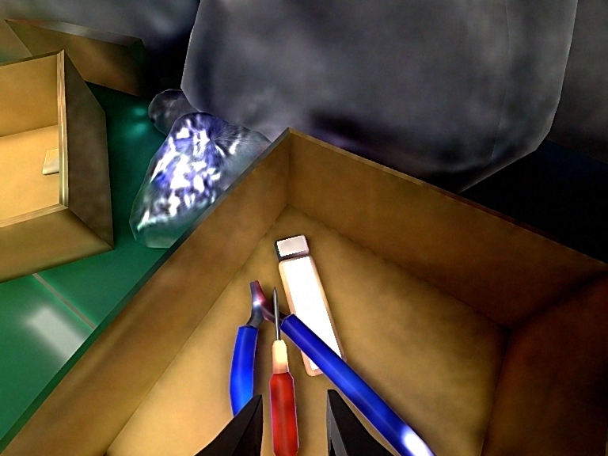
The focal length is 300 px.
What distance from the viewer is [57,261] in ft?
0.692

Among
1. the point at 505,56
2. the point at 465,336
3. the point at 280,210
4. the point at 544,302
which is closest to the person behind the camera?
the point at 505,56

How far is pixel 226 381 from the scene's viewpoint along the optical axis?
18.1cm

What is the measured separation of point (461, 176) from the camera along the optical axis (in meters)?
0.163

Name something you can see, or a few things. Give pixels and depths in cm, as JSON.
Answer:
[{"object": "small red handled screwdriver", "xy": [279, 378], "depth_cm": 16.4}, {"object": "blue handled cutters", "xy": [392, 435], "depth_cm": 15.0}]

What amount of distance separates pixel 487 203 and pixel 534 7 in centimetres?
15.2

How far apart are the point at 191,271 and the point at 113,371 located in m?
0.057

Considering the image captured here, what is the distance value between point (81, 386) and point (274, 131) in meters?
0.188

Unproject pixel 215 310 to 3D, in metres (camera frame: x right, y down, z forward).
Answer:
(-0.059, 0.055, 0.201)

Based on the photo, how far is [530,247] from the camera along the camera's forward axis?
0.159m

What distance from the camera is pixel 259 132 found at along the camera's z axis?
0.771ft

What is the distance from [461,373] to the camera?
185mm

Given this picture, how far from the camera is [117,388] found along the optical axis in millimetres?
150

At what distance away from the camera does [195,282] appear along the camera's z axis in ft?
0.564

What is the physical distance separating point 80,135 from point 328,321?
22.2cm

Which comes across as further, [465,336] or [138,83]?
[138,83]

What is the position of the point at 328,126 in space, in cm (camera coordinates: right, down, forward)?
(1.7, -7.0, 20.5)

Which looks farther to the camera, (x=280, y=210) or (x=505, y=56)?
(x=280, y=210)
